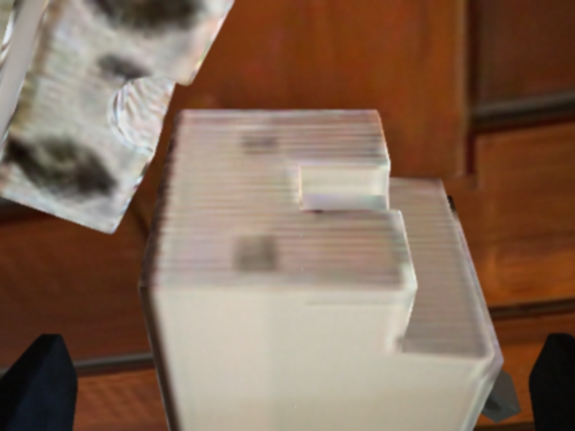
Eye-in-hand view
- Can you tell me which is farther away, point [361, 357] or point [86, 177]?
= point [361, 357]
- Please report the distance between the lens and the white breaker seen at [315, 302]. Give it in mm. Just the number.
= 80
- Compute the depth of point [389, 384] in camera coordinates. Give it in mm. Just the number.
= 93
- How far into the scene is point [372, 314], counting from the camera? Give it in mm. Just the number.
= 82
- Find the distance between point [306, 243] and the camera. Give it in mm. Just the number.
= 83
